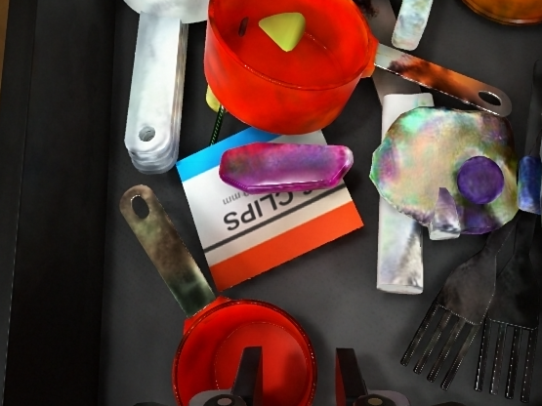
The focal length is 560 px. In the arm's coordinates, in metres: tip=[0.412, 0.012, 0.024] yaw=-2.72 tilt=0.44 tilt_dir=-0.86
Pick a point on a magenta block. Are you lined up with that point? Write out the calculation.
Magenta block: at (249, 178)
Spot straight below the gripper: (310, 369)
Error right in the image ≈ -0.025 m
Error up in the image ≈ 0.080 m
Image right, in the arm's axes = (cos(yaw), sin(yaw)) = (cos(-2.72), sin(-2.72)) = (-0.912, -0.409)
Image up, in the arm's axes = (-sin(yaw), cos(yaw)) = (0.409, -0.912)
Move = error right · image right + error up · image up = -0.025 · (-0.912, -0.409) + 0.080 · (0.409, -0.912) = (0.056, -0.063) m
Goal = tip + move = (0.412, 0.012) + (0.056, -0.063) = (0.468, -0.051) m
Distance to move = √(0.056² + (-0.063)²) = 0.084 m
Lined up (within 0.02 m)? 0.084 ≥ 0.02, so no
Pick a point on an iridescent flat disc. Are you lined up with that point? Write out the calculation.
Iridescent flat disc: at (432, 152)
Spot straight below the gripper: (310, 369)
Error right in the image ≈ 0.054 m
Error up in the image ≈ 0.090 m
Image right, in the arm's axes = (cos(yaw), sin(yaw)) = (cos(-2.72), sin(-2.72)) = (-0.912, -0.409)
Image up, in the arm's axes = (-sin(yaw), cos(yaw)) = (0.409, -0.912)
Move = error right · image right + error up · image up = 0.054 · (-0.912, -0.409) + 0.090 · (0.409, -0.912) = (-0.012, -0.104) m
Goal = tip + move = (0.412, 0.012) + (-0.012, -0.104) = (0.400, -0.092) m
Distance to move = √((-0.012)² + (-0.104)²) = 0.105 m
Lined up (within 0.02 m)? 0.105 ≥ 0.02, so no
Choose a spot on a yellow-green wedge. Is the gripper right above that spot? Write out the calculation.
Yellow-green wedge: at (295, 23)
Spot straight below the gripper: (310, 369)
Error right in the image ≈ -0.008 m
Error up in the image ≈ 0.166 m
Image right, in the arm's axes = (cos(yaw), sin(yaw)) = (cos(-2.72), sin(-2.72)) = (-0.912, -0.409)
Image up, in the arm's axes = (-sin(yaw), cos(yaw)) = (0.409, -0.912)
Move = error right · image right + error up · image up = -0.008 · (-0.912, -0.409) + 0.166 · (0.409, -0.912) = (0.075, -0.148) m
Goal = tip + move = (0.412, 0.012) + (0.075, -0.148) = (0.487, -0.136) m
Distance to move = √(0.075² + (-0.148)²) = 0.166 m
Lined up (within 0.02 m)? 0.166 ≥ 0.02, so no
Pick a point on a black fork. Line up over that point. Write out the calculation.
Black fork: at (513, 283)
Spot straight below the gripper: (310, 369)
Error right in the image ≈ 0.088 m
Error up in the image ≈ 0.036 m
Image right, in the arm's axes = (cos(yaw), sin(yaw)) = (cos(-2.72), sin(-2.72)) = (-0.912, -0.409)
Image up, in the arm's axes = (-sin(yaw), cos(yaw)) = (0.409, -0.912)
Move = error right · image right + error up · image up = 0.088 · (-0.912, -0.409) + 0.036 · (0.409, -0.912) = (-0.066, -0.069) m
Goal = tip + move = (0.412, 0.012) + (-0.066, -0.069) = (0.346, -0.057) m
Distance to move = √((-0.066)² + (-0.069)²) = 0.095 m
Lined up already (within 0.02 m)? 0.095 ≥ 0.02, so no
